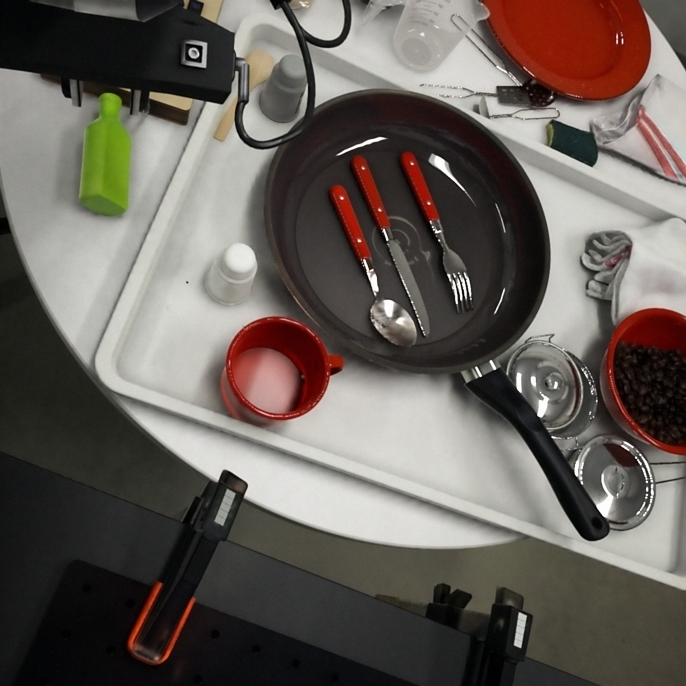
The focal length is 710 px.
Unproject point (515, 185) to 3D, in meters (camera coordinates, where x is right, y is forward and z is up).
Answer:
(0.191, 0.785, 0.174)

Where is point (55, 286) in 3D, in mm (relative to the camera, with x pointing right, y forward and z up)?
(-264, 650, 51)

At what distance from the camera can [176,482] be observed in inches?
52.68

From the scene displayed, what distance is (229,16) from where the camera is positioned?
2.603 feet

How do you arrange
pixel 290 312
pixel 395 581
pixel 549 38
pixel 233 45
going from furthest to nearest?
pixel 395 581
pixel 549 38
pixel 290 312
pixel 233 45

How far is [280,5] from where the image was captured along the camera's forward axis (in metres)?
0.445

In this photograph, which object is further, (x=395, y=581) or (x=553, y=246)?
(x=395, y=581)

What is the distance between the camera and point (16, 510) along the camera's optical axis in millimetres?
406

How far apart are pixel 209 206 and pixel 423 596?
1.001 meters

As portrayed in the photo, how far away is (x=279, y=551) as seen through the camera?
1.359m

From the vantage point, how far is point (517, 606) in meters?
0.453

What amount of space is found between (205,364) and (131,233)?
0.149m

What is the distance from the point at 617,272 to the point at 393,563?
83.5 cm

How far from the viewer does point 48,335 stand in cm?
134.3

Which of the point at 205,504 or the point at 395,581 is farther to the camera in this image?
the point at 395,581

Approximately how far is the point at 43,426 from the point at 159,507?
10.19 inches

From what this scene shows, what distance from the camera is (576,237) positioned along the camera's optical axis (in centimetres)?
84.7

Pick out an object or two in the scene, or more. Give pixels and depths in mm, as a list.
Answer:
- small green bottle [111,194]: 655 mm
- red handled utensil [390,322]: 730 mm
- red mug [282,368]: 687 mm
